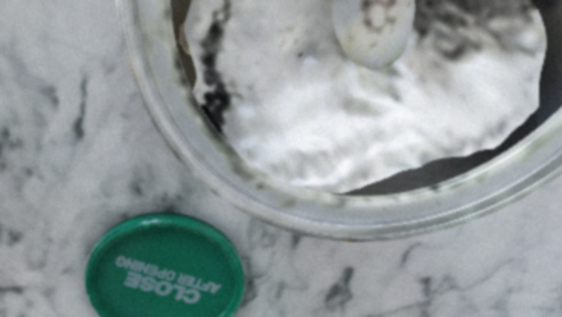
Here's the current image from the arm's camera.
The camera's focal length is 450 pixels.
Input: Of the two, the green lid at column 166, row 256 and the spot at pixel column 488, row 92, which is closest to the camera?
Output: The spot at pixel column 488, row 92
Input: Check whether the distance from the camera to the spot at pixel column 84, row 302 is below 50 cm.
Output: Yes
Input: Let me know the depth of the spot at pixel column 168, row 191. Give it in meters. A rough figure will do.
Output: 0.21 m
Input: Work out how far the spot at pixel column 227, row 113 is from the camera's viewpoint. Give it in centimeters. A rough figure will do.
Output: 10 cm
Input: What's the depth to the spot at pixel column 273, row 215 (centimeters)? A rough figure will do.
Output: 8 cm
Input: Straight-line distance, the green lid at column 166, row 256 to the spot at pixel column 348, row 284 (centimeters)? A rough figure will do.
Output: 10 cm
